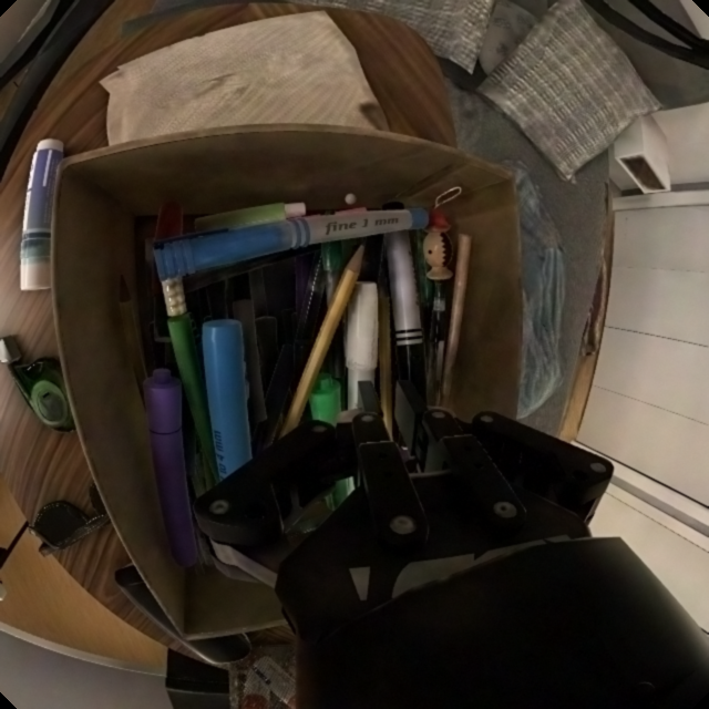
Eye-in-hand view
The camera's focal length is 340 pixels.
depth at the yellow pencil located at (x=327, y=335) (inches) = 6.4
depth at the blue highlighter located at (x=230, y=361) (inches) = 5.1
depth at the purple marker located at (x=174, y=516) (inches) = 5.5
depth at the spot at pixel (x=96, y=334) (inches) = 4.5
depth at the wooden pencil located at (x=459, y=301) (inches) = 7.2
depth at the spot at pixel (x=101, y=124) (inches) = 5.6
